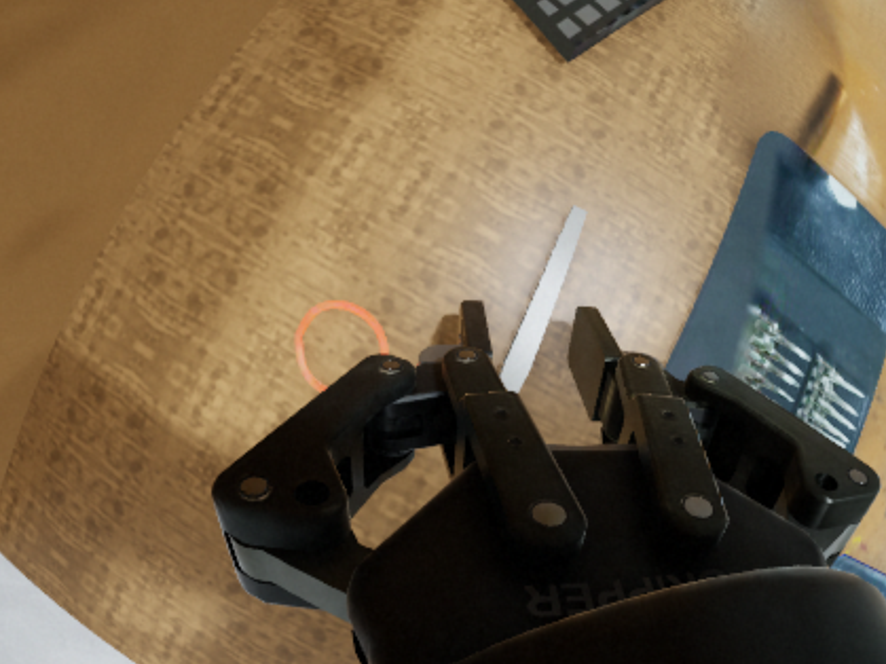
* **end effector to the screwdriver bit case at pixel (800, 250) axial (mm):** 28
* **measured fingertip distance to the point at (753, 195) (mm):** 118
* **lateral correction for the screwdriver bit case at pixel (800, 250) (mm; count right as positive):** 127
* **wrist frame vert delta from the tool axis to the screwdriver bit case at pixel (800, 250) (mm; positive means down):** -22
